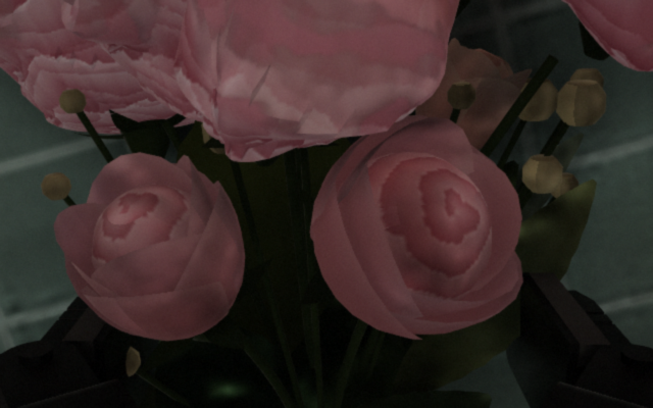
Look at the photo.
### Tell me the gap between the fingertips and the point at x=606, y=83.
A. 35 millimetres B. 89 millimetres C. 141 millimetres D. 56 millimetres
B. 89 millimetres

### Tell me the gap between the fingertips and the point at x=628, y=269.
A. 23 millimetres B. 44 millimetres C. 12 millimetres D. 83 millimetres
D. 83 millimetres

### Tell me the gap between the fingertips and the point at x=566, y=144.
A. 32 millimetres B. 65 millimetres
B. 65 millimetres

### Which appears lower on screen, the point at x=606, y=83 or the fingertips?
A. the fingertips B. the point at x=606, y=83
A. the fingertips

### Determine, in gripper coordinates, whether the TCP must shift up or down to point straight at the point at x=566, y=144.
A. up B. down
A. up

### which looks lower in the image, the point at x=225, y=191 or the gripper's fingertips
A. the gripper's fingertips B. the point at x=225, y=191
A. the gripper's fingertips

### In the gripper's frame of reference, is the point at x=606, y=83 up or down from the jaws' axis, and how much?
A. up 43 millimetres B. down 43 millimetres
A. up 43 millimetres

